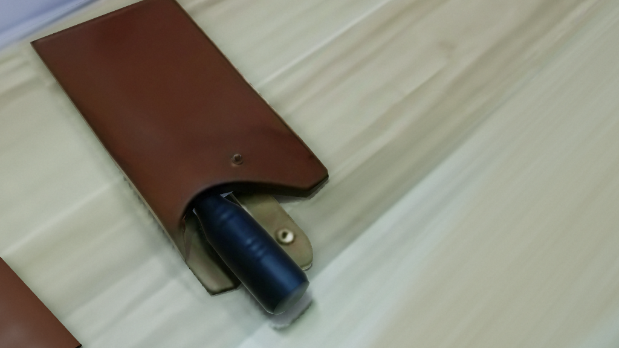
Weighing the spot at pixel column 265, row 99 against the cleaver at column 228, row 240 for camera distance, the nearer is the cleaver at column 228, row 240.
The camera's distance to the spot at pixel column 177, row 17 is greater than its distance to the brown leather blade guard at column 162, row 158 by 9.5 centimeters.
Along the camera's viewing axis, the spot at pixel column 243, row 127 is 43.0 centimeters out.
